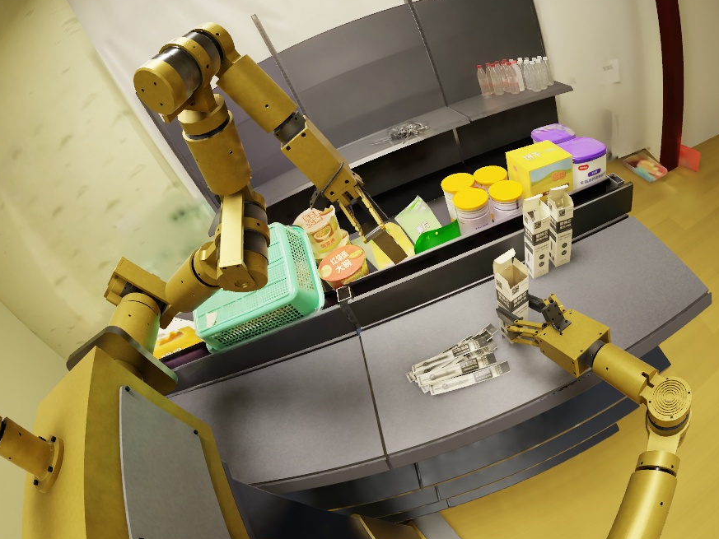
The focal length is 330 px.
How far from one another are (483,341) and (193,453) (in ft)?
1.940

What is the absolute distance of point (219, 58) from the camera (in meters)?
0.284

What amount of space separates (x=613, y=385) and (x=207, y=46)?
627 mm

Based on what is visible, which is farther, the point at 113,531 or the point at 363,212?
the point at 363,212

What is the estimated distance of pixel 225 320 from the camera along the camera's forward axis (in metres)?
0.798

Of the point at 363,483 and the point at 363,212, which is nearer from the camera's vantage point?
the point at 363,483

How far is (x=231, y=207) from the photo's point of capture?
443mm

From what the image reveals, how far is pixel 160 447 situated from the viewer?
31.7 centimetres

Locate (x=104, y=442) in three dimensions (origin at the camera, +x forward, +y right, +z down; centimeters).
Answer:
(23.7, -26.1, 17.5)

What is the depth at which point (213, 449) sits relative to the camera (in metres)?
0.439

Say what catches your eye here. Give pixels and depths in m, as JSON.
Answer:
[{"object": "green plastic basket", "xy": [229, 313], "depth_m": 0.805}]

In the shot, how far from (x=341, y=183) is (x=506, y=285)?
0.345 metres

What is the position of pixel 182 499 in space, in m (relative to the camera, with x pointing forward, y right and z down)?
(0.278, -0.201, 0.261)

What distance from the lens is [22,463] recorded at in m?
0.164

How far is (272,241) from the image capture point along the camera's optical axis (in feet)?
2.782

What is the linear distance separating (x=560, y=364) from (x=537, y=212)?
0.386 metres

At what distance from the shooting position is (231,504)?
0.359 metres

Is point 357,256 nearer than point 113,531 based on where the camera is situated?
No
